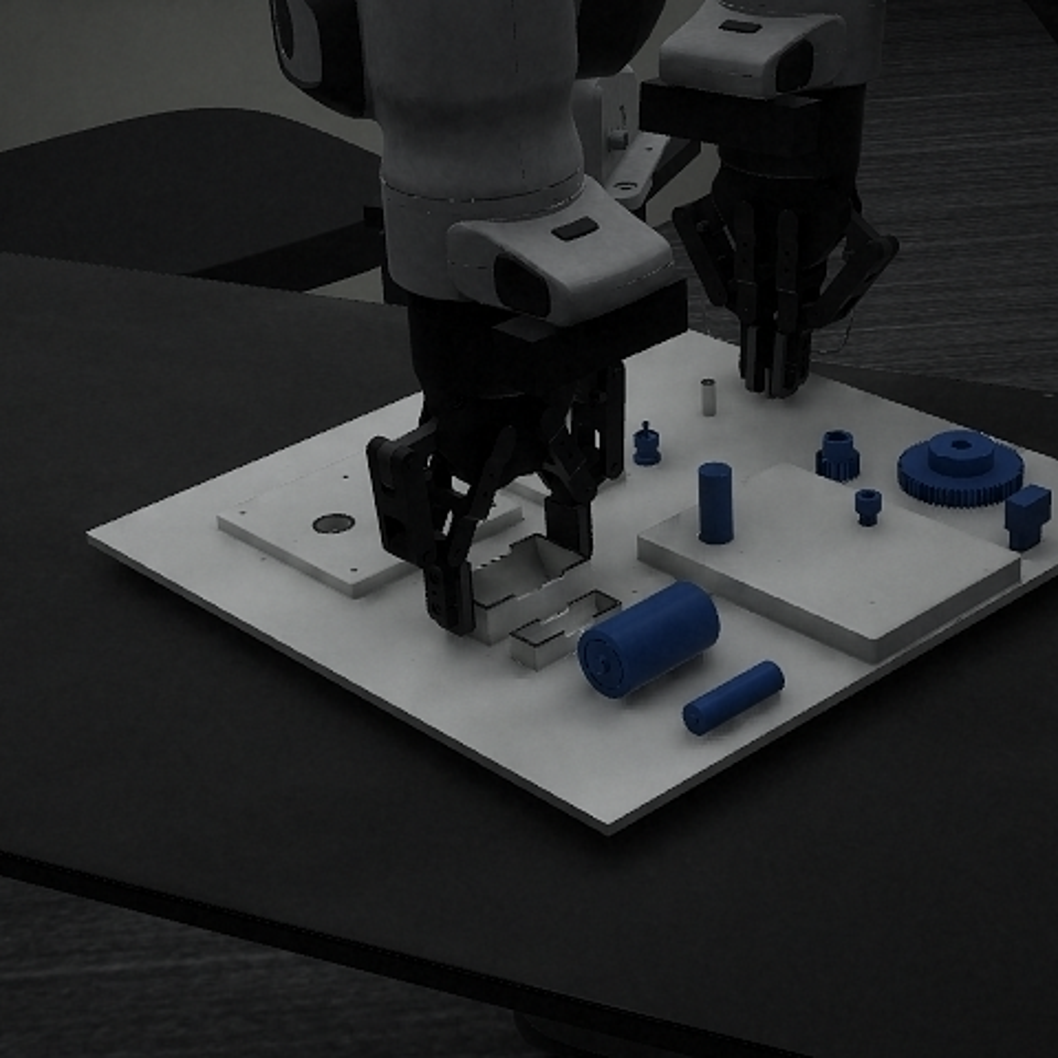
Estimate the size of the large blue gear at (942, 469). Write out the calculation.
True span ~ 6.3 cm
Edge pixels: (897, 469), (1024, 469)
Span in the image = 1024 - 897 = 127 px
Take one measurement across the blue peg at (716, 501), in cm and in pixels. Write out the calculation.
True span ~ 3.9 cm
Edge pixels: (716, 462), (716, 544)
Span in the image = 544 - 462 = 82 px
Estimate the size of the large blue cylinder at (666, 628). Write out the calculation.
True span ~ 6.7 cm
Edge pixels: (584, 675), (714, 602)
Span in the image = sqrt((714 - 584)**2 + (675 - 602)**2) = 149 px
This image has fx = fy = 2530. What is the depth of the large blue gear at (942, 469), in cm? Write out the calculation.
Depth = focal length * true span / span in the image = 2530 * 6.3 / 127 = 125.5 cm
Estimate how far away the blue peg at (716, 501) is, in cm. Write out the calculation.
Depth = focal length * true span / span in the image = 2530 * 3.9 / 82 = 120.3 cm
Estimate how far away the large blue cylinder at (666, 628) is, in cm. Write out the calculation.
Depth = focal length * true span / span in the image = 2530 * 6.7 / 149 = 113.8 cm
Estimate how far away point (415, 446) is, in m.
1.110
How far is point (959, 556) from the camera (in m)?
1.179
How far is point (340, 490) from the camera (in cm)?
129.3
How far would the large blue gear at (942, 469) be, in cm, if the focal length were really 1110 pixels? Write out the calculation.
Depth = focal length * true span / span in the image = 1110 * 6.3 / 127 = 55.1 cm
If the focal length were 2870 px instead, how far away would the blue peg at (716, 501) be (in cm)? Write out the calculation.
Depth = focal length * true span / span in the image = 2870 * 3.9 / 82 = 136.5 cm
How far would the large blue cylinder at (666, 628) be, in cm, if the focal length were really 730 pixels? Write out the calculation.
Depth = focal length * true span / span in the image = 730 * 6.7 / 149 = 32.8 cm
